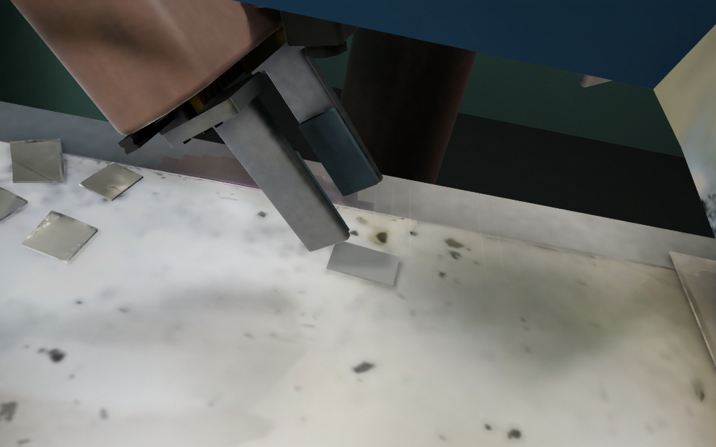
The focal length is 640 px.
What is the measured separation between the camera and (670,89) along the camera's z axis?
15.3 cm

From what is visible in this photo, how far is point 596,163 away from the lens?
1921 millimetres

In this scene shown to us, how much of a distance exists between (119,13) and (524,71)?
183.3 cm

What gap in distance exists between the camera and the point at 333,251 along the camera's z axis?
1.042 ft

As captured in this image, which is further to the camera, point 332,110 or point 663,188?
point 663,188

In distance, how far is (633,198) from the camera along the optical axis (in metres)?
1.808

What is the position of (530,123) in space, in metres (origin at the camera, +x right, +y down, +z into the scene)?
(0.538, -0.313, 2.008)

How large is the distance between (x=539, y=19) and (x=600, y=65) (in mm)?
23

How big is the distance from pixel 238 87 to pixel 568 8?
13.2 centimetres

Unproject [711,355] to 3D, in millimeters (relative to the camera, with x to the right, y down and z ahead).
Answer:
(172, 64, 313)

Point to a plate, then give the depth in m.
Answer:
(26, 165), 0.325 m

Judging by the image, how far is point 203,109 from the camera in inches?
9.36

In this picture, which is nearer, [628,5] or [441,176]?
[628,5]

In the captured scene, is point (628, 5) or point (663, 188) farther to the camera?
point (663, 188)

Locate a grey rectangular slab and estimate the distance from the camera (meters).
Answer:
(372, 263), 0.316 meters

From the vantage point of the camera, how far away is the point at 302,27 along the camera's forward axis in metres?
0.243

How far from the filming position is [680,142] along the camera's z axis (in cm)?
14.4

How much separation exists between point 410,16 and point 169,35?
0.093 m

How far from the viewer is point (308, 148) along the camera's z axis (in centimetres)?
170.2
